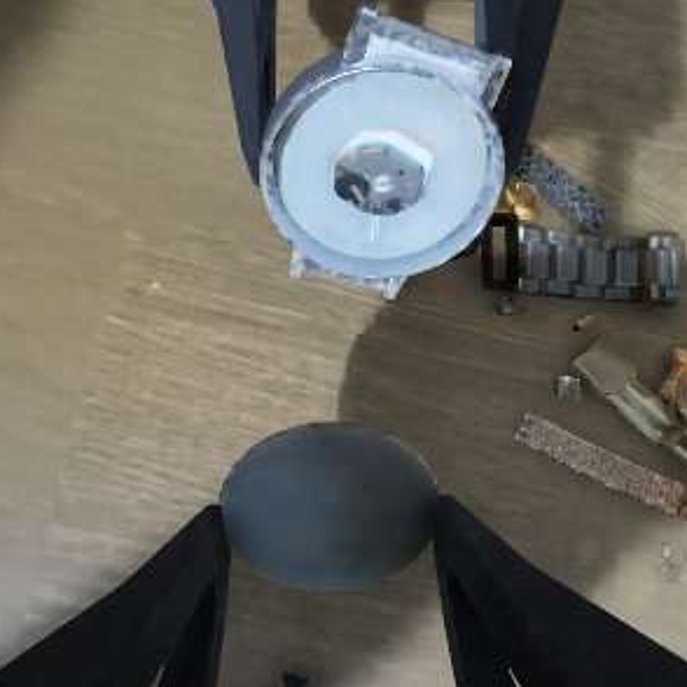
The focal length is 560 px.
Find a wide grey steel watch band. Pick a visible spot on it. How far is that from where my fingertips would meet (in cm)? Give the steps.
Where the fingertips would meet: at (330, 524), depth ≈ 11.7 cm
Wide grey steel watch band: at (587, 276), depth ≈ 18.8 cm
Forward = object depth − fingertip depth = 18.8 − 11.7 = 7.1 cm
Right of the fingertips ≈ 8.2 cm
Down from the fingertips ≈ -6.8 cm
Distance = √(forward² + right² + down²) = √(7.1² + 8.2² + (-6.8)²) = 12.8 cm
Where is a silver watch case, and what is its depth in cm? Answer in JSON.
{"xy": [391, 43], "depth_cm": 9.0}
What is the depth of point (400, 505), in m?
0.113
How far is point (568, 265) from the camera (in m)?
0.188
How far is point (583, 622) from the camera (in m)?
0.067
